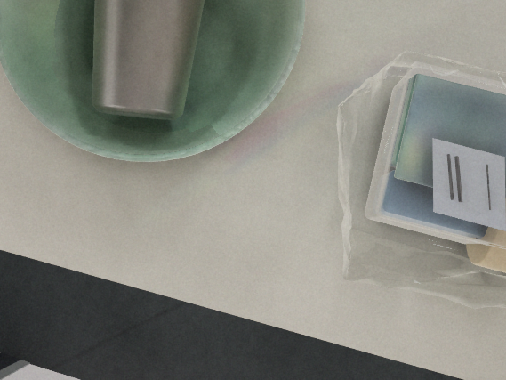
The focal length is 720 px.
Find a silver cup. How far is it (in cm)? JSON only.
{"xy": [145, 38], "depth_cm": 31.1}
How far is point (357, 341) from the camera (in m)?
0.35
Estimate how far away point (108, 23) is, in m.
0.32
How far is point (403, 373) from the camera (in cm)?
107.9
